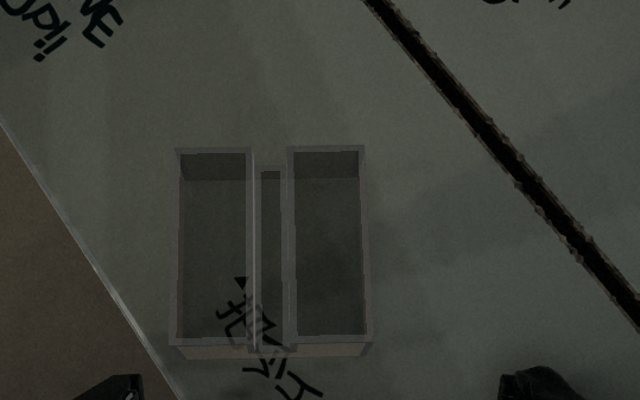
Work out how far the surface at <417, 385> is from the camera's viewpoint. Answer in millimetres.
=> 129
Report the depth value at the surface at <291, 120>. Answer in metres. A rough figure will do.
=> 0.14
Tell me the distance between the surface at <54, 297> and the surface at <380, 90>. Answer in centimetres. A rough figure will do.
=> 17
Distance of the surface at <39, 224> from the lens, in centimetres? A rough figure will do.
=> 28
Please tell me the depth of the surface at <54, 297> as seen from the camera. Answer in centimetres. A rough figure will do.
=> 27
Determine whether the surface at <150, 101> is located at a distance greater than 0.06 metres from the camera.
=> yes
